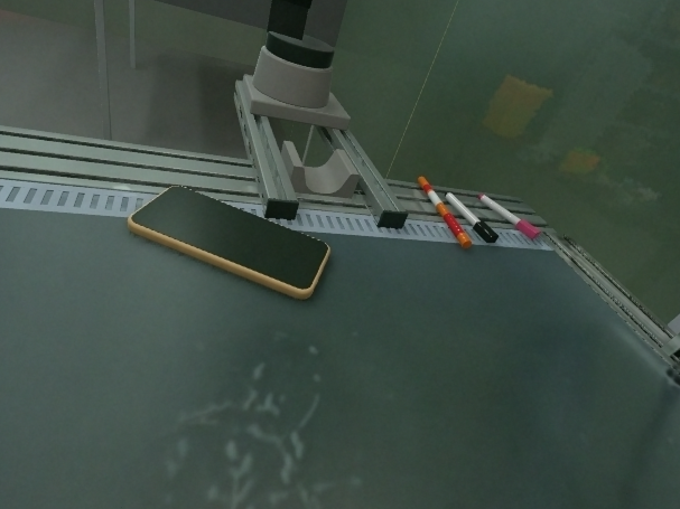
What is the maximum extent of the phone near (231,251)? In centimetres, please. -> ~15.4 cm
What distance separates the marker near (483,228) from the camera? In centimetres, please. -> ~46.6 cm
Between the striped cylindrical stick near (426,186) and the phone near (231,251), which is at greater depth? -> the striped cylindrical stick
